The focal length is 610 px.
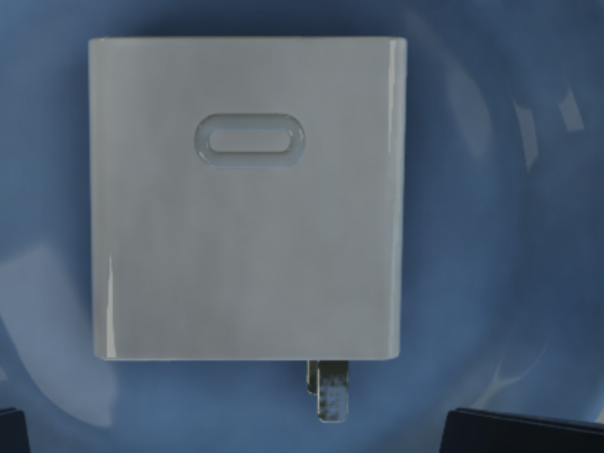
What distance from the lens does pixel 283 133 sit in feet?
0.364

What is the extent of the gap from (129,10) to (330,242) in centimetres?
6.8

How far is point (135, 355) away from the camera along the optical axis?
11.3cm

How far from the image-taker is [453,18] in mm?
140

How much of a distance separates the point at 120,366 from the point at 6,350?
0.088 ft

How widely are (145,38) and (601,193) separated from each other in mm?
102

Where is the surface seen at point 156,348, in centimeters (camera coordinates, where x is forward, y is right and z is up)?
(11.4, -2.7, -2.2)

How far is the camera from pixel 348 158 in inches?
4.47

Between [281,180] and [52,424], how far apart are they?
0.268 feet

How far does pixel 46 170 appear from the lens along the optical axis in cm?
13.2

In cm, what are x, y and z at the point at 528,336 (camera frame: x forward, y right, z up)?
(15.1, 5.0, -2.4)

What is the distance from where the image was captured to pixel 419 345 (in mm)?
152

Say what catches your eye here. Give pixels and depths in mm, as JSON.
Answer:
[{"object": "white charger", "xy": [218, 171], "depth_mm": 110}]

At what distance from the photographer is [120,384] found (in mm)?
142

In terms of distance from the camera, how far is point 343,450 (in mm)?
153
